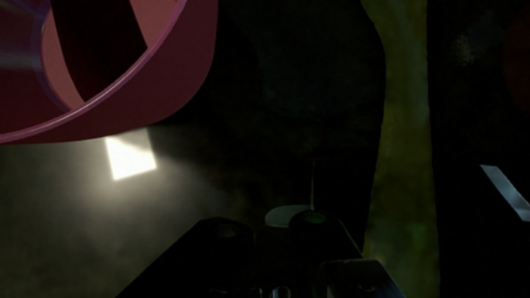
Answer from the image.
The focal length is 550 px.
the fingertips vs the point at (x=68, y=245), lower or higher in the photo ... higher
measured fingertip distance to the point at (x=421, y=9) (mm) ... 58
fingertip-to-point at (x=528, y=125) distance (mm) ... 47
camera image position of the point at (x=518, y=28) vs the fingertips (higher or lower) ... higher
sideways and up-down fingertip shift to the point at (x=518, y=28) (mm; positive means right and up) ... +41, +47
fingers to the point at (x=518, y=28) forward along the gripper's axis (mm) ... 23
